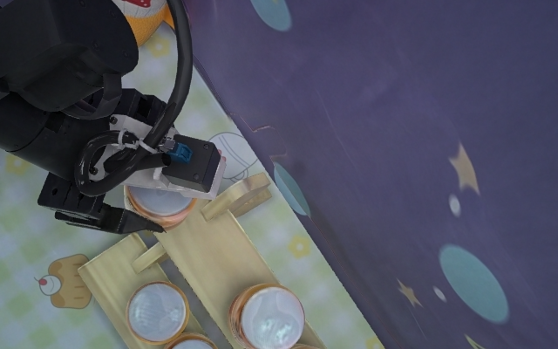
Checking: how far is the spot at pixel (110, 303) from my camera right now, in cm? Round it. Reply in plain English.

I'd say 68 centimetres.

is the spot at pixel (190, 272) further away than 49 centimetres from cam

yes

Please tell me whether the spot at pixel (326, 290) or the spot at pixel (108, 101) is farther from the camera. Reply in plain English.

It would be the spot at pixel (326, 290).

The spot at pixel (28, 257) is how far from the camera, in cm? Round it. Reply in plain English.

71 centimetres, roughly.

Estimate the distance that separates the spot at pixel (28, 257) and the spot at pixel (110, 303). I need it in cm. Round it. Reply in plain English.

Around 12 centimetres.

